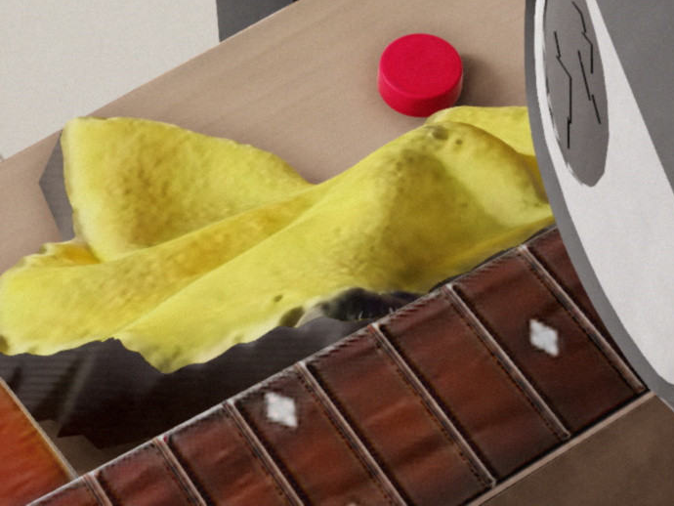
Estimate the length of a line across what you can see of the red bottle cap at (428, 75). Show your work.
True size: about 2.9 cm
Edges: (378, 75), (462, 75)
Size in pixels = 462 - 378 = 84 px
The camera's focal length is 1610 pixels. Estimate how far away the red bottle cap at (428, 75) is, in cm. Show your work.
Depth = focal length * true size / size in pixels = 1610 * 2.9 / 84 = 55.6 cm
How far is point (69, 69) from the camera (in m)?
1.701
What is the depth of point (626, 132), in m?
0.211
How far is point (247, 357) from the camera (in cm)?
40.7
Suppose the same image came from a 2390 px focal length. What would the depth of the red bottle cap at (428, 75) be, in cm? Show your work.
Depth = focal length * true size / size in pixels = 2390 * 2.9 / 84 = 82.5 cm
